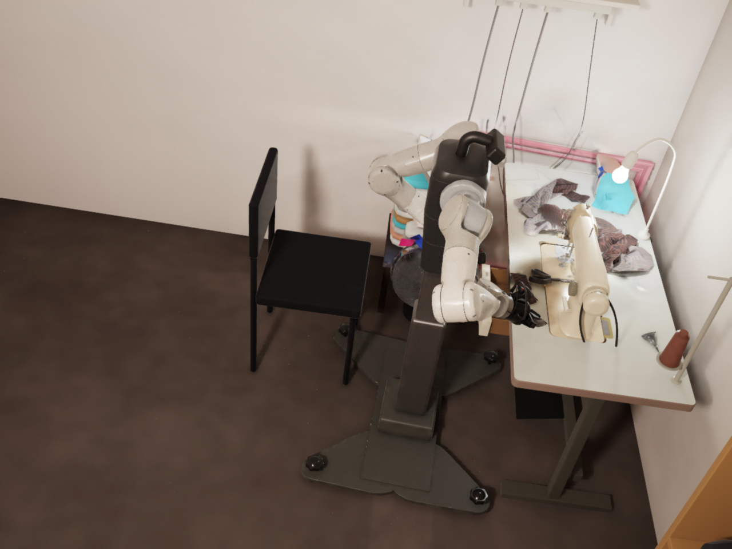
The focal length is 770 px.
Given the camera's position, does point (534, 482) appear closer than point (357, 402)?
Yes

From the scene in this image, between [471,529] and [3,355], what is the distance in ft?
6.485

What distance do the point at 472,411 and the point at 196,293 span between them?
1344mm

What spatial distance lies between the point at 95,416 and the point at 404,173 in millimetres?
1528

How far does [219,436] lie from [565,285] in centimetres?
140.6

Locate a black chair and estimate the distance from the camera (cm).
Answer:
(323, 286), 296.8 cm

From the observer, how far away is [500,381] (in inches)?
130.36

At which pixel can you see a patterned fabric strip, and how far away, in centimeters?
(547, 194), 305.3 centimeters

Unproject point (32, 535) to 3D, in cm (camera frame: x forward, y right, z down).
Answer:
(259.4, -111.8, 87.4)

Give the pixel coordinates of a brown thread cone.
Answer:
[681, 336]

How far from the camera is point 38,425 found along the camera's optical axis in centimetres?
292.0

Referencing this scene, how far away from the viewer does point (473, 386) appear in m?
3.275

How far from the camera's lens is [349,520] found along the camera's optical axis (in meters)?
2.751

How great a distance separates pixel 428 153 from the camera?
2456mm

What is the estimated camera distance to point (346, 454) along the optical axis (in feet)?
9.498

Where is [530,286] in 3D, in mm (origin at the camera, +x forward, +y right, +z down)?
(2644, 561, 40)

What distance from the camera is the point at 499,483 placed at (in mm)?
2927

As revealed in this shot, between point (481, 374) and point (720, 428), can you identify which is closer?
point (720, 428)

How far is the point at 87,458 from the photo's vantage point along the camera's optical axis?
2832mm

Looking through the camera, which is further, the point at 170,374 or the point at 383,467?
the point at 170,374
